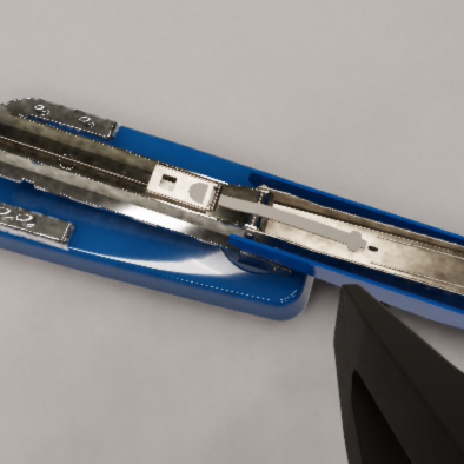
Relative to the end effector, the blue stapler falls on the right.
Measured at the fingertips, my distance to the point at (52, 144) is 5.3 in.
